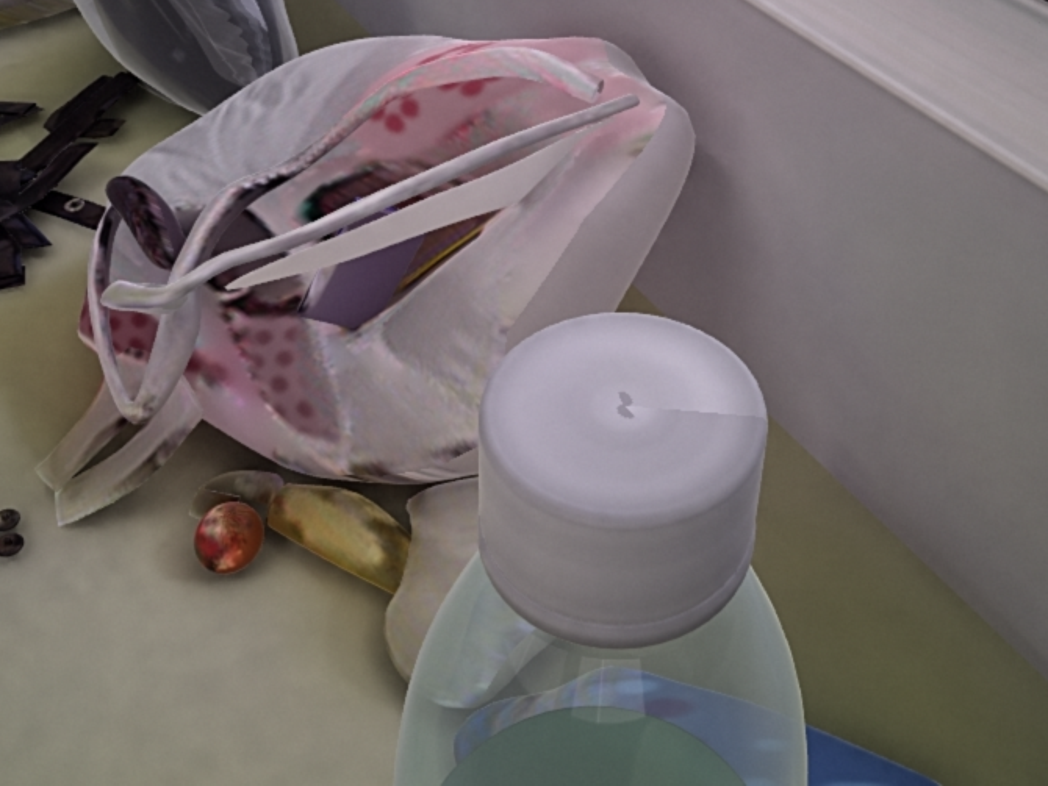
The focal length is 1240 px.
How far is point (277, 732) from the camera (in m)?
0.346
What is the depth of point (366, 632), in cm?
37.1
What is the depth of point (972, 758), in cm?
34.2
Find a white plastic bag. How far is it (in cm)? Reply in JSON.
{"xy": [343, 346], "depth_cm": 40.5}
